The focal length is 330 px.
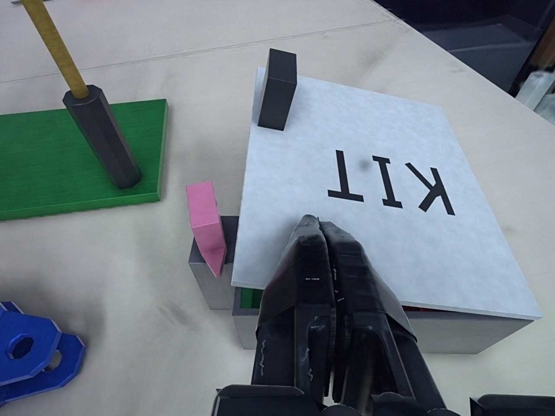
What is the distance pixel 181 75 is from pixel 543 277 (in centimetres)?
32.0

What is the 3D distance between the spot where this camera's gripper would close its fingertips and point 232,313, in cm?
4.5

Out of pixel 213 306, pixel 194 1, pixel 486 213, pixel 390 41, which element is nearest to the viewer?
pixel 486 213

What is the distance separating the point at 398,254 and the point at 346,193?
0.031 meters

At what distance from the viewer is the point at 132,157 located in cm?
20.2

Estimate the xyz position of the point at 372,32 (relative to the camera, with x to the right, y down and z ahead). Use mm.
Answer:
(107, -197, 365)

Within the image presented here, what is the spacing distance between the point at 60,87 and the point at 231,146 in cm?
18.8

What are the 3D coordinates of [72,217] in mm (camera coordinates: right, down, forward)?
(-131, 6, 208)

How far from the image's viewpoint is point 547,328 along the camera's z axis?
16.1cm

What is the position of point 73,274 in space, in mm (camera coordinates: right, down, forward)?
(-115, 37, 183)

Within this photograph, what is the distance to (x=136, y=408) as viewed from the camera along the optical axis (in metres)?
0.142

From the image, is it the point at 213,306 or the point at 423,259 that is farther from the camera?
the point at 213,306

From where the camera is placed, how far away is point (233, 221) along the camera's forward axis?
14.2 centimetres

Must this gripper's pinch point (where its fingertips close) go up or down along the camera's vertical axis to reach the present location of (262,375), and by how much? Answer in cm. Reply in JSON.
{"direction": "down", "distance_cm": 2.1}

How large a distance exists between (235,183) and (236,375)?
0.120 m

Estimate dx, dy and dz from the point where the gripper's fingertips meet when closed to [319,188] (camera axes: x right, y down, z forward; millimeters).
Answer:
(3, -15, 18)

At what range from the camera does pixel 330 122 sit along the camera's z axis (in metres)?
0.158

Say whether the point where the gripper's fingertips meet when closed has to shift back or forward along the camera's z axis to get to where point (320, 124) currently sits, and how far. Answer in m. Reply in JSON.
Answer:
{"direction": "forward", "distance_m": 0.044}

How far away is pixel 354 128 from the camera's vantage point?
0.160 m

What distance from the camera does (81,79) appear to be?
160 mm

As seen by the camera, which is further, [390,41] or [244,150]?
[390,41]

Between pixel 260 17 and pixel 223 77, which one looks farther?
pixel 260 17

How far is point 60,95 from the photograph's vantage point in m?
0.296

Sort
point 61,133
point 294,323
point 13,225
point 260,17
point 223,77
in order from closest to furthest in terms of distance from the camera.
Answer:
point 294,323, point 13,225, point 61,133, point 223,77, point 260,17

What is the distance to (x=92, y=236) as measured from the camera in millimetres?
199

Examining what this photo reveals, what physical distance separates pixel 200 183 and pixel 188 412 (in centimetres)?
10.0

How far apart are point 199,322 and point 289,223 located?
85 mm
